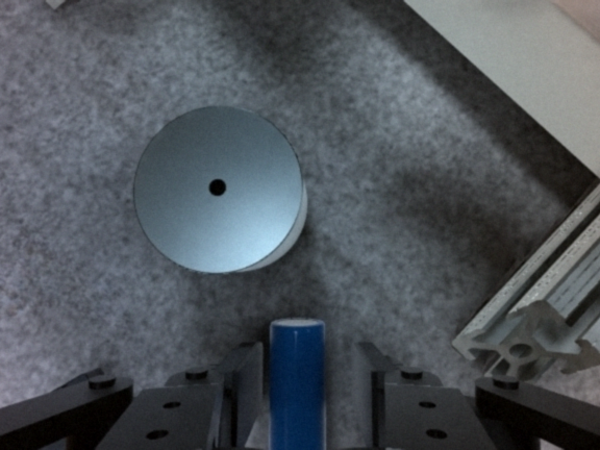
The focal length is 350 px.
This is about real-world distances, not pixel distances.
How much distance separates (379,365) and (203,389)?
5.1cm

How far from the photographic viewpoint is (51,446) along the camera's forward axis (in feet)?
0.366

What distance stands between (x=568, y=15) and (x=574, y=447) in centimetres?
8.4

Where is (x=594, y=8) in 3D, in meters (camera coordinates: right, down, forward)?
(0.061, -0.045, 0.070)

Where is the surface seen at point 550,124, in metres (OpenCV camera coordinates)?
(0.071, -0.029, 0.097)

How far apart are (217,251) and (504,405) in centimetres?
7.6

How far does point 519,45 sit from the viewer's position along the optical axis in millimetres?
87

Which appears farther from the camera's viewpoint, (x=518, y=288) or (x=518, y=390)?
(x=518, y=288)

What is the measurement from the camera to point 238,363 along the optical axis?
9.5cm

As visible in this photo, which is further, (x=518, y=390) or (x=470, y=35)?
(x=470, y=35)

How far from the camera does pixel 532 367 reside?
113mm

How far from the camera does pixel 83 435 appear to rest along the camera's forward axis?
68 millimetres

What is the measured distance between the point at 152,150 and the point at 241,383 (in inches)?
2.73

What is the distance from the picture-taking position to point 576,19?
0.072 metres

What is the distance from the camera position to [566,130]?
9.5 centimetres

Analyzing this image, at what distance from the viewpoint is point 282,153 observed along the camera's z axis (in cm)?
10.1

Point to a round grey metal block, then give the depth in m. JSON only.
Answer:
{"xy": [238, 188], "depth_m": 0.100}

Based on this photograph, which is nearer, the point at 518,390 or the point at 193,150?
the point at 518,390
